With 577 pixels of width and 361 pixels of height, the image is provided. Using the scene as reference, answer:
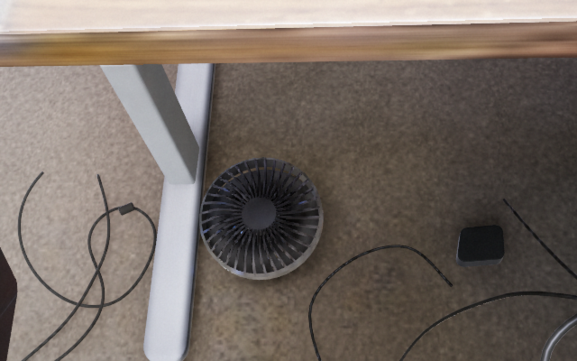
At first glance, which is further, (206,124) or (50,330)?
(206,124)

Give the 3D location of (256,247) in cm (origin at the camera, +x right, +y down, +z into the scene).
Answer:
(-5.3, 11.1, 111.3)

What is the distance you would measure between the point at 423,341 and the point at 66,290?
61.7cm

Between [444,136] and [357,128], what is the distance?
16.0 centimetres

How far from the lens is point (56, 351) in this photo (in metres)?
1.126

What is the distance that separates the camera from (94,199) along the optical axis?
125.4 centimetres

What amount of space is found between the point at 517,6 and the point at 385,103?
1.022m

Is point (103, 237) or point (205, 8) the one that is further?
point (103, 237)

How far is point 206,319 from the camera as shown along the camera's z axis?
1.122 meters

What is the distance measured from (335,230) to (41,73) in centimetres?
71.9

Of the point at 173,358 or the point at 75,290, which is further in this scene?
the point at 75,290

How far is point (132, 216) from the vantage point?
1.228m

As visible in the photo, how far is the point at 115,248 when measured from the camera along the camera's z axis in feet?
3.942

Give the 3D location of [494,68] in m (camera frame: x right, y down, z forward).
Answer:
(0.396, -0.216, 1.289)

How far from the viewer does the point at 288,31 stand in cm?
27.7

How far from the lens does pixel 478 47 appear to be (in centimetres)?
27.8

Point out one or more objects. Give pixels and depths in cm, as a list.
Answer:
- floor fan [277, 211]: 110.3 cm

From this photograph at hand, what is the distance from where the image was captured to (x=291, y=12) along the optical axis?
0.909ft
